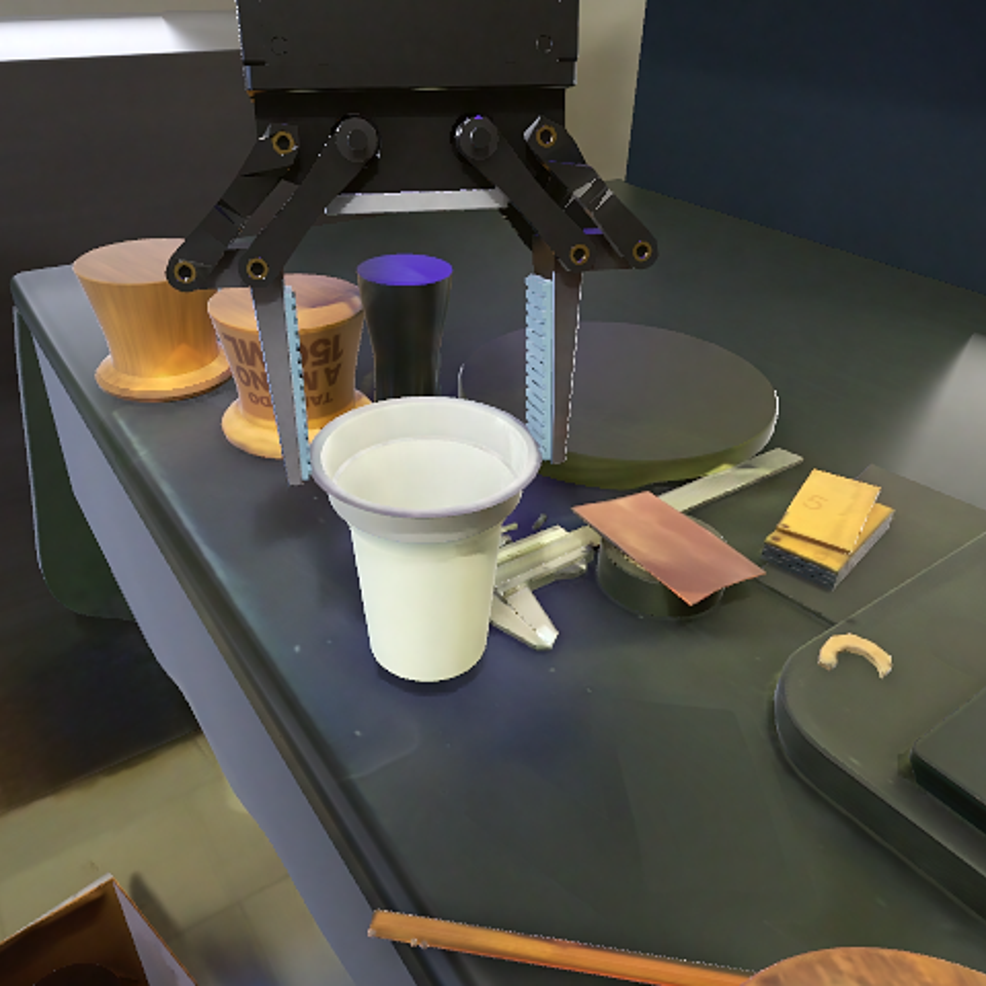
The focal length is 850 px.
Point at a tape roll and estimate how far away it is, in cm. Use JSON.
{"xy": [617, 578], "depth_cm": 37.6}
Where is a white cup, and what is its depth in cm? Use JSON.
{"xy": [473, 457], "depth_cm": 32.0}
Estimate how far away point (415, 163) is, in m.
0.247
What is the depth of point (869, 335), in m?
0.644
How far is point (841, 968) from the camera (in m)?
0.150
